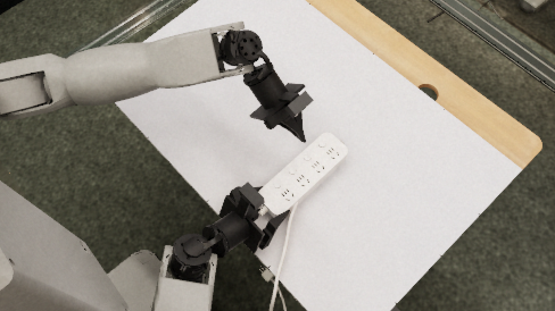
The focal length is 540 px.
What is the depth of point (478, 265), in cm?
162.0
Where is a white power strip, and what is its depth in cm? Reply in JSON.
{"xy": [316, 165], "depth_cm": 108.5}
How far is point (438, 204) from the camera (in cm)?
106.0
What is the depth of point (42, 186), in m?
1.842
